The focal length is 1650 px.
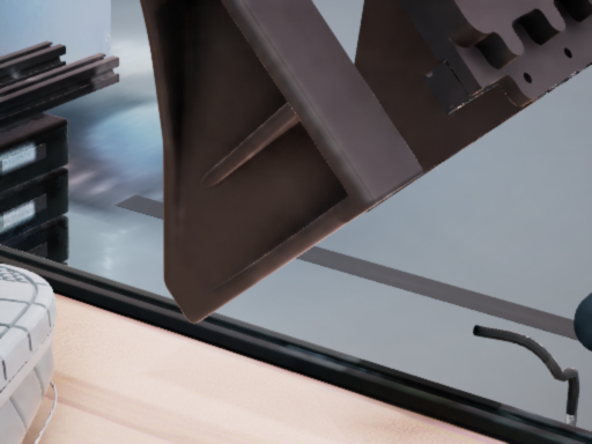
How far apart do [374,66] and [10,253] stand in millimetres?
577

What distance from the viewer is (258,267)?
13.69 inches

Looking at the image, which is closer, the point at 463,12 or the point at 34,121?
the point at 463,12

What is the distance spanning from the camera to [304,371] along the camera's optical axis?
2.812ft

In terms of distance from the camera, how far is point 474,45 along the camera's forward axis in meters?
0.321

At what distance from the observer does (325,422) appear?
79.9 centimetres

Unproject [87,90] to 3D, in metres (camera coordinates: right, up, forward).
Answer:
(-0.156, 0.098, 1.231)

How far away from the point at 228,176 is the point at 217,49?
2.8cm

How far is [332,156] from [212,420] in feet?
1.646

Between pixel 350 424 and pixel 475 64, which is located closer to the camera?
pixel 475 64

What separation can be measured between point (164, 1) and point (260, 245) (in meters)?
0.056

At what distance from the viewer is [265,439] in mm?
782

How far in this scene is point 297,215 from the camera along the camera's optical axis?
341mm

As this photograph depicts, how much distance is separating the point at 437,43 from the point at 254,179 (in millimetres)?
52

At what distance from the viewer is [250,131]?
34.1 centimetres

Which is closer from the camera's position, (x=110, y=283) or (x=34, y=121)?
(x=110, y=283)

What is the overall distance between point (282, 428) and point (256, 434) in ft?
0.047

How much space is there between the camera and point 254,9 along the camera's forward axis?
31.0 cm

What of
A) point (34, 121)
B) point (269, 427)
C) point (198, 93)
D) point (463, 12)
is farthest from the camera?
point (34, 121)

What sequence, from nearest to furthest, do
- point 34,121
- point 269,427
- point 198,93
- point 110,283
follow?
1. point 198,93
2. point 269,427
3. point 110,283
4. point 34,121

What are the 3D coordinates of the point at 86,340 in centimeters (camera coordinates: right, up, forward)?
(-11.0, -6.2, 86.7)

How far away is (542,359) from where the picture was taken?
2.614ft

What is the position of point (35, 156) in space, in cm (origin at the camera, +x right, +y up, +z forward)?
(-18.4, 4.6, 116.6)
